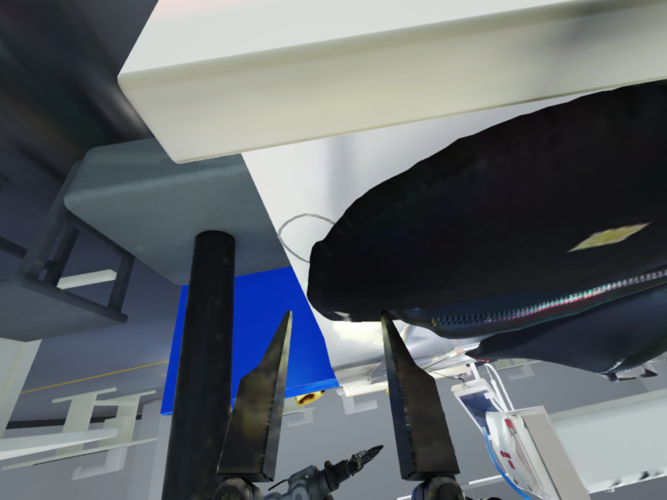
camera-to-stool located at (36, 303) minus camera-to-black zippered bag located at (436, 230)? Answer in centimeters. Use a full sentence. The depth gap between the black zippered bag located at (436, 230) and the farther stool located at (36, 303) is 57.2cm.
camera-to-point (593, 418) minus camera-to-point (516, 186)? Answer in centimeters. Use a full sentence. The depth gap between point (516, 186) and the farther point (593, 418) is 44.3cm.
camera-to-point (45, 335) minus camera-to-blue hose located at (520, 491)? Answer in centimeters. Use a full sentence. The depth gap between the blue hose located at (520, 491) and the farther point (45, 335) is 32.5cm.
